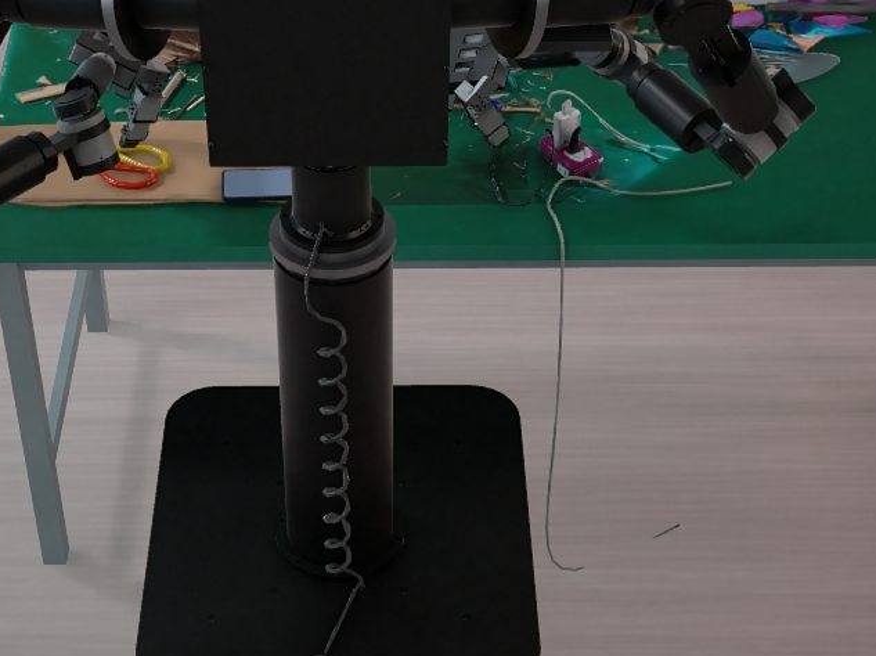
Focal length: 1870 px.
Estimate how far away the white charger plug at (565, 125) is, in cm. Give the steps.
True size: about 7.4 cm
Endpoints: (564, 145), (568, 99)
Size in pixels = sqrt((568 - 564)^2 + (145 - 99)^2) = 46 px
Depth = focal length * true size / size in pixels = 1870 * 7.4 / 46 = 300.8 cm
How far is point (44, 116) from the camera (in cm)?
305.5
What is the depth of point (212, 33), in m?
2.126
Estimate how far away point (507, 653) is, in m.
2.590
